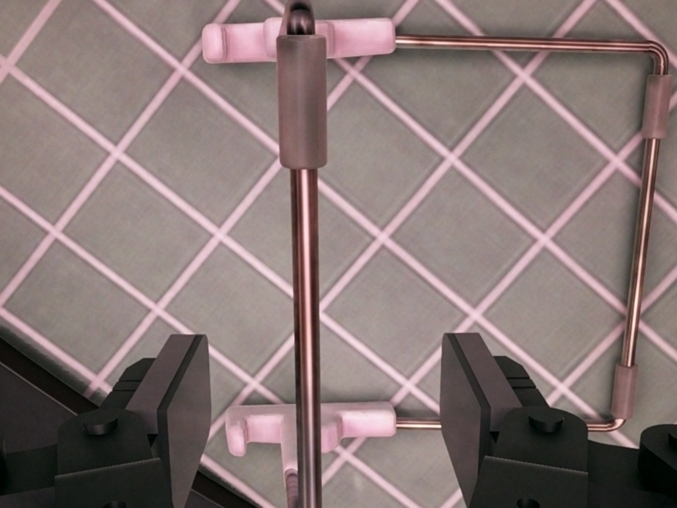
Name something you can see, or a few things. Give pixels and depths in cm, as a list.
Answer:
- wire stand [311,426]: 14.5 cm

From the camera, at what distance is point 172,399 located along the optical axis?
0.400ft

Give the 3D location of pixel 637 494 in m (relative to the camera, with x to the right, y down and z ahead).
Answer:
(0.041, 0.033, 0.103)

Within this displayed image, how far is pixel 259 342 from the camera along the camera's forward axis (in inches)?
11.72

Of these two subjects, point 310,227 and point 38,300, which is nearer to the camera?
point 310,227

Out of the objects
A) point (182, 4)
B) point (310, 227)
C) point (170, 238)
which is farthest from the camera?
point (170, 238)

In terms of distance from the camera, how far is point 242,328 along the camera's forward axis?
0.296 metres

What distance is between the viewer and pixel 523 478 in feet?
0.287

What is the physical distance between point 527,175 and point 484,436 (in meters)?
0.179

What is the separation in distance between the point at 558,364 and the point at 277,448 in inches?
4.62

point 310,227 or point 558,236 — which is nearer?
point 310,227

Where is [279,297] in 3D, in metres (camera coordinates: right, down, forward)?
(-0.023, 0.017, 0.293)

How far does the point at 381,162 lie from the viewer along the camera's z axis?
0.922 ft

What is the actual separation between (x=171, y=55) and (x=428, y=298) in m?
0.131

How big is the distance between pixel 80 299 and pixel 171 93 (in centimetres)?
8.7

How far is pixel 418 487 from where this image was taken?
0.314 m

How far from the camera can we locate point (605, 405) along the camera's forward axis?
30.6 centimetres

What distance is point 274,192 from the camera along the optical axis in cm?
28.3
